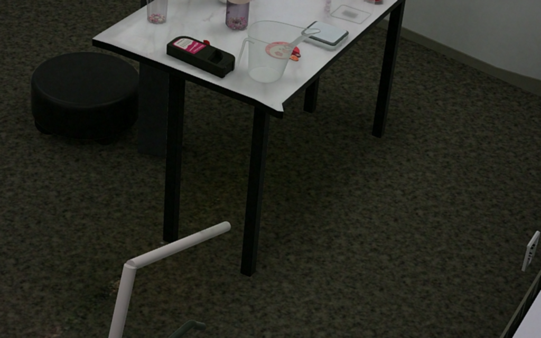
Going straight from the black tool case at (191, 48) to the clear measuring jug at (277, 49) covers 32 cm.
Of the point at (287, 316) and the point at (426, 2), the one farther from the camera is the point at (426, 2).
The estimated depth of the purple bottle at (234, 14) from the camera is 411 cm.
